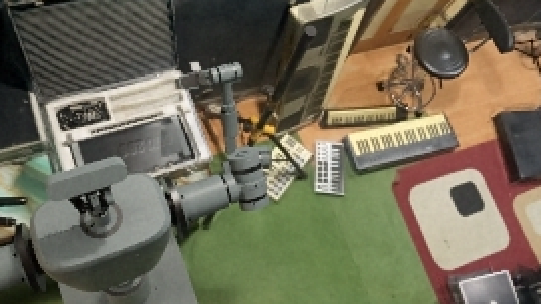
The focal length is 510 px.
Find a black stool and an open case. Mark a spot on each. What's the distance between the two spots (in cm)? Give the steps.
Black stool: pixel (449, 51), depth ≈ 283.6 cm
Open case: pixel (77, 31), depth ≈ 173.9 cm
Gap across the image ≈ 162.7 cm
Depth gap = 283.6 - 173.9 = 109.7 cm
Straight-line distance = √(gap across the image² + depth gap²) = √(162.7² + 109.7²) = 196.2 cm
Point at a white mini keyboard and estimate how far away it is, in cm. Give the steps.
Pixel: (326, 158)
Edges: (328, 142), (328, 194)
Apparent span = 194 - 142 = 52 px
True span ≈ 31.4 cm
Depth = focal length · true span / apparent span = 510 · 31.4 / 52 = 308.0 cm
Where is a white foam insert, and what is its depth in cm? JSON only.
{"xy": [127, 103], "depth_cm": 195.0}
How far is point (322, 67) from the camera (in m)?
2.588
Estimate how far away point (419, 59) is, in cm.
278.1
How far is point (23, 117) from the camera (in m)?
1.812
